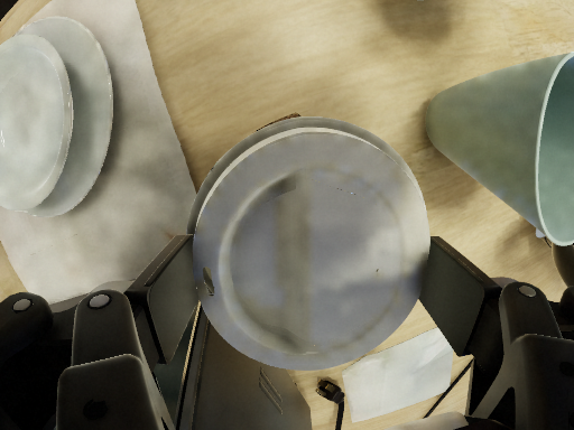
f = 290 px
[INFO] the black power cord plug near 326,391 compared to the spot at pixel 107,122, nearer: The spot at pixel 107,122.
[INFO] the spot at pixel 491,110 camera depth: 0.100 metres.
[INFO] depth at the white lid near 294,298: 0.090 metres.
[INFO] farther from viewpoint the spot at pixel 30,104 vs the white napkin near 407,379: The white napkin near 407,379.
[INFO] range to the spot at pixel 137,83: 0.175 metres.
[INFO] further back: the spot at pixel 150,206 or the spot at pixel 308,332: The spot at pixel 150,206.
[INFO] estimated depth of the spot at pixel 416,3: 0.159 metres.
